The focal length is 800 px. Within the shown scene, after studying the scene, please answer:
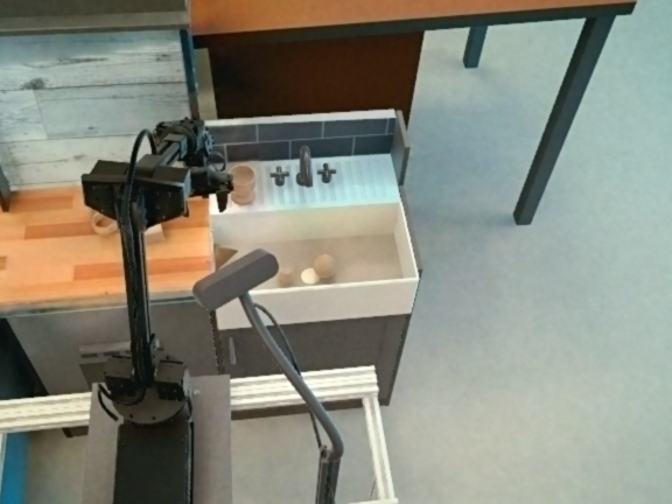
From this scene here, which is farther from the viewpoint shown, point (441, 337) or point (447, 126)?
point (447, 126)

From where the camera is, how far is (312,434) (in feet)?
5.669

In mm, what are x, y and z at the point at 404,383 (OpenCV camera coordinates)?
(155, 298, 1811)

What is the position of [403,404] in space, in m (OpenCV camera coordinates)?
(0.150, 0.340, 1.781)

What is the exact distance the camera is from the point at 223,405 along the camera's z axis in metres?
1.103

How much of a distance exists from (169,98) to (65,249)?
0.307 m

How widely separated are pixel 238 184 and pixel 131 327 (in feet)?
1.548

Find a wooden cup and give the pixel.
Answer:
(243, 184)

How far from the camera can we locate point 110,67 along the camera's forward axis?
120.0 centimetres

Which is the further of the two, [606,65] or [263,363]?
[606,65]

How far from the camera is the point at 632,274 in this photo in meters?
2.021

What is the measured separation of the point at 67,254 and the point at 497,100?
4.814ft

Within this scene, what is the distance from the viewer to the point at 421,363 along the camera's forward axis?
184.3 centimetres

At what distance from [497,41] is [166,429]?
1895 mm

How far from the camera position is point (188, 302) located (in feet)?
4.358

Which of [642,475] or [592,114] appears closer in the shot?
[642,475]

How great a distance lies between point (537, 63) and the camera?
247.3 centimetres

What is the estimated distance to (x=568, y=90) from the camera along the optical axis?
5.599 ft
